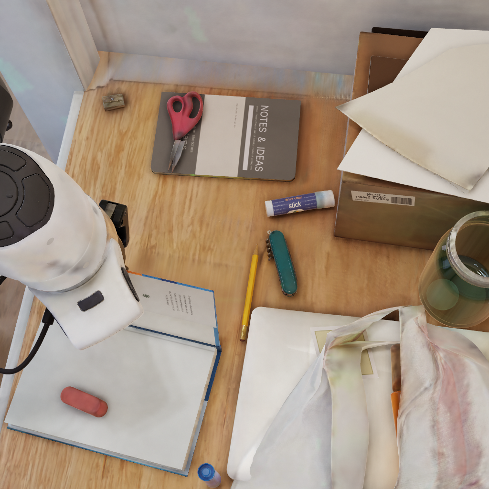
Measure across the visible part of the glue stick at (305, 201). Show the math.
Actual size ≈ 6.4 cm
Edges: (287, 204), (334, 198)
Size in the image = √((334 - 287)² + (204 - 198)²) = 47 px
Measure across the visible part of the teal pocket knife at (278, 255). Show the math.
Actual size ≈ 9.3 cm
Edges: (271, 231), (290, 296)
Size in the image = √((290 - 271)² + (296 - 231)²) = 68 px
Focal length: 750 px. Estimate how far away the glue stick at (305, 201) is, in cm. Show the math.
Distance from the camera = focal length × actual size / size in the image = 750 × 6.4 / 47 = 102.1 cm
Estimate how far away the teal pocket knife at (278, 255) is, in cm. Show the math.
Distance from the camera = focal length × actual size / size in the image = 750 × 9.3 / 68 = 102.6 cm
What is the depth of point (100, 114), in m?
1.105
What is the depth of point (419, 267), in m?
0.997
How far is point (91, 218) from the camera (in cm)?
56.1
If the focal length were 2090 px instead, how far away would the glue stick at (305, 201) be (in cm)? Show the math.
Distance from the camera = focal length × actual size / size in the image = 2090 × 6.4 / 47 = 284.6 cm
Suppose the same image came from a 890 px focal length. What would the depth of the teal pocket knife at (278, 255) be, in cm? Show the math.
Distance from the camera = focal length × actual size / size in the image = 890 × 9.3 / 68 = 121.7 cm
